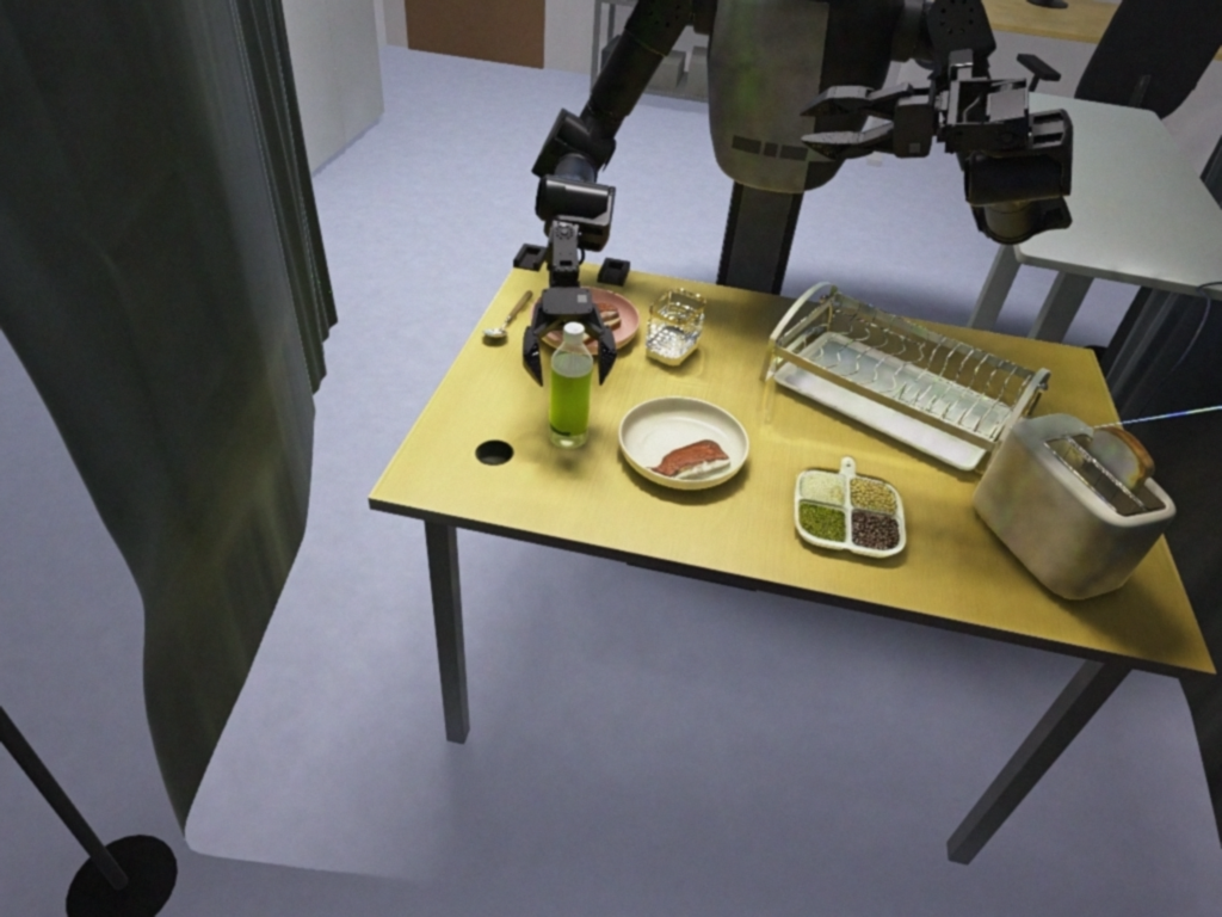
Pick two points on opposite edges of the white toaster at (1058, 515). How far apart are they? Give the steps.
Physical size ≈ 17.2 cm
Edges: (1020, 561), (1100, 465)
Size in the image = √((1100 − 1020)² + (561 − 465)²) = 125 px
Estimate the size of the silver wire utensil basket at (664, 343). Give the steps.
Physical size ≈ 14.6 cm
Edges: (668, 364), (680, 288)
Size in the image = √((680 − 668)² + (364 − 288)²) = 77 px
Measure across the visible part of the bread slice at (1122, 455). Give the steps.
Physical size ≈ 9.5 cm
Edges: (1094, 430), (1147, 478)
Size in the image = √((1147 − 1094)² + (478 − 430)²) = 72 px
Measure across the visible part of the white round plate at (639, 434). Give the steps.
Physical size ≈ 21.0 cm
Edges: (619, 430), (746, 455)
Size in the image = √((746 − 619)² + (455 − 430)²) = 129 px
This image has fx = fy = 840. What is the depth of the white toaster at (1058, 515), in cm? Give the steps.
Depth = focal length × physical size / size in the image = 840 × 17.2 / 125 = 115.6 cm
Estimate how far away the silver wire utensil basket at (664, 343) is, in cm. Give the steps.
Depth = focal length × physical size / size in the image = 840 × 14.6 / 77 = 159.3 cm
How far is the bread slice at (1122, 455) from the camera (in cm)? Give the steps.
Depth = focal length × physical size / size in the image = 840 × 9.5 / 72 = 110.8 cm
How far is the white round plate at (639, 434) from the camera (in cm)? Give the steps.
Depth = focal length × physical size / size in the image = 840 × 21.0 / 129 = 136.7 cm
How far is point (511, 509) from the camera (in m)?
1.257
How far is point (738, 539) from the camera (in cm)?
124.6
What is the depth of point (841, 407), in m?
1.484
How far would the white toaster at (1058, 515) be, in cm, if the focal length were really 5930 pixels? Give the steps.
Depth = focal length × physical size / size in the image = 5930 × 17.2 / 125 = 816.0 cm
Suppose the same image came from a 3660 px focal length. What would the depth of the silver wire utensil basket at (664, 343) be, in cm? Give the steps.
Depth = focal length × physical size / size in the image = 3660 × 14.6 / 77 = 694.0 cm
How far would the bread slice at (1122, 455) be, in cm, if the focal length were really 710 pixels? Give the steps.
Depth = focal length × physical size / size in the image = 710 × 9.5 / 72 = 93.7 cm
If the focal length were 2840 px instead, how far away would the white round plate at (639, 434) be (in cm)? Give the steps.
Depth = focal length × physical size / size in the image = 2840 × 21.0 / 129 = 462.3 cm
